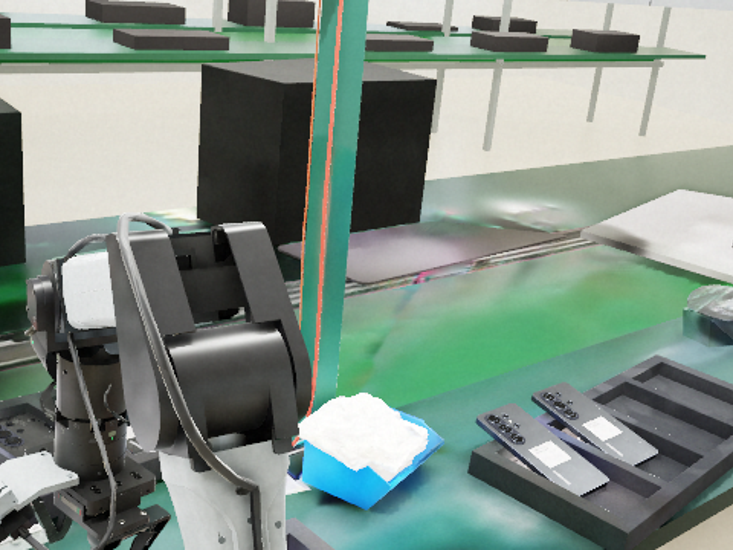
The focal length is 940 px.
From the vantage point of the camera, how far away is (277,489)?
52.8 cm

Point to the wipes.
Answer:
(353, 428)

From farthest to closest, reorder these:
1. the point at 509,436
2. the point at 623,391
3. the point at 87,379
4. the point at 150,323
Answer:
the point at 623,391 → the point at 509,436 → the point at 87,379 → the point at 150,323

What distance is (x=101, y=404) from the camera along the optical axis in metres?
0.757

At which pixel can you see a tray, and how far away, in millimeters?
(645,394), 1377 millimeters

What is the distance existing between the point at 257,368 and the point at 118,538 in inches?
12.30

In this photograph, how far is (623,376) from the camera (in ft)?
4.630

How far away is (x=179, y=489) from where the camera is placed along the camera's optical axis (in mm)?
521

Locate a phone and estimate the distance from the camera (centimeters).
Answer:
(571, 413), 126.6 centimeters

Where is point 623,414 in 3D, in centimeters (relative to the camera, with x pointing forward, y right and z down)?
(129.3, 35.7, 19.4)

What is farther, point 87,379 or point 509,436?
point 509,436

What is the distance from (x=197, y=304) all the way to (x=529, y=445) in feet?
2.359

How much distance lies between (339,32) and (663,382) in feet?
2.588

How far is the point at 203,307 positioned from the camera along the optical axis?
1.848ft

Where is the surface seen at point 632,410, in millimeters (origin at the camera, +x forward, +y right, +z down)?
(1358, 389, 197)

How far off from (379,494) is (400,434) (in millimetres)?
83

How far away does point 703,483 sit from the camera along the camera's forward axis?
117.2cm

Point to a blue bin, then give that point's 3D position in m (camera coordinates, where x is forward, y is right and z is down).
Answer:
[367, 482], at (1.068, 0.001, 0.235)

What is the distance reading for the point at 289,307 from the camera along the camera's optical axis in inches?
21.66

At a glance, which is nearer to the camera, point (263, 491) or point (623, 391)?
point (263, 491)

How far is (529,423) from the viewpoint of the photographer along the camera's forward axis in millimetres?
1223
